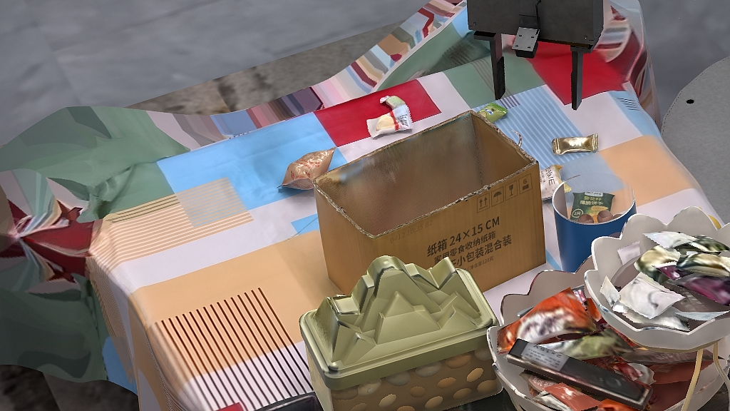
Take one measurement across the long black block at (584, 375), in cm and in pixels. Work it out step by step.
True size ≈ 17.0 cm
Edge pixels: (510, 349), (649, 399)
Size in pixels = √((649 - 510)² + (399 - 349)²) = 148 px
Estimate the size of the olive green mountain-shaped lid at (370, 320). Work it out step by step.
True size ≈ 21.7 cm
Edge pixels: (303, 340), (478, 288)
Size in pixels = √((478 - 303)² + (340 - 288)²) = 183 px
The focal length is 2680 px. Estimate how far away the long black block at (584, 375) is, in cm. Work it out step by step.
Depth = focal length × true size / size in pixels = 2680 × 17.0 / 148 = 307.8 cm
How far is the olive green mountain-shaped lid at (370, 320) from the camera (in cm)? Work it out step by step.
Depth = focal length × true size / size in pixels = 2680 × 21.7 / 183 = 317.8 cm
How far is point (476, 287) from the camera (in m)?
3.183
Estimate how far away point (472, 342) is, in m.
3.116
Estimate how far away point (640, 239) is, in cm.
297.9
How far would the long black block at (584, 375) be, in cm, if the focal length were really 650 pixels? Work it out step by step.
Depth = focal length × true size / size in pixels = 650 × 17.0 / 148 = 74.7 cm
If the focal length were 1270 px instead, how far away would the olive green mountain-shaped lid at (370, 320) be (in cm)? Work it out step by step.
Depth = focal length × true size / size in pixels = 1270 × 21.7 / 183 = 150.6 cm
